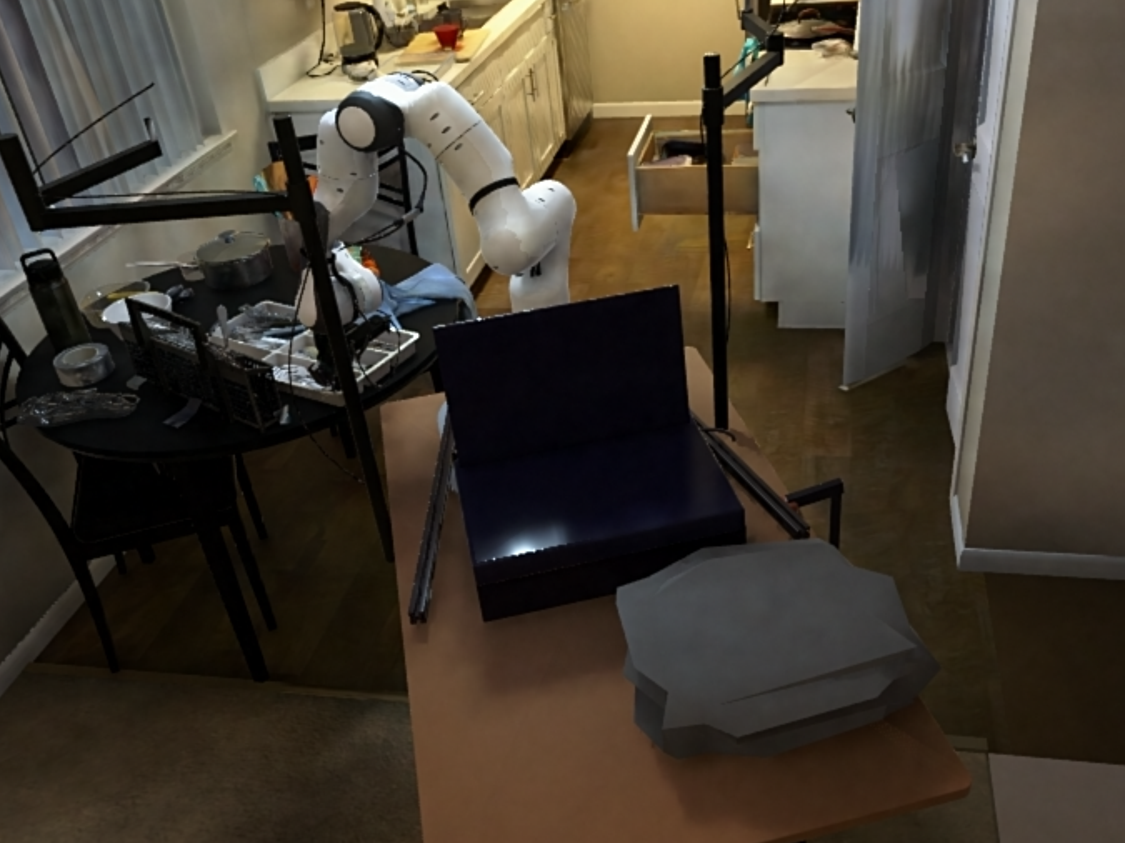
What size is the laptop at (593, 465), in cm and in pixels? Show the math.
Real size ≈ 40.7 cm
Opposite edges: (561, 304), (611, 556)
Apparent size = sqrt((611 - 561)^2 + (556 - 304)^2) = 257 px
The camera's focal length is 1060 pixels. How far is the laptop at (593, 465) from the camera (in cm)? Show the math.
Depth = focal length * real size / apparent size = 1060 * 40.7 / 257 = 167.9 cm
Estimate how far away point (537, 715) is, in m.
1.480
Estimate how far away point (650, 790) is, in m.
1.361
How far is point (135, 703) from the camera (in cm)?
261.2
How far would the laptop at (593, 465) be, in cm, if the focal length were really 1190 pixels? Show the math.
Depth = focal length * real size / apparent size = 1190 * 40.7 / 257 = 188.5 cm
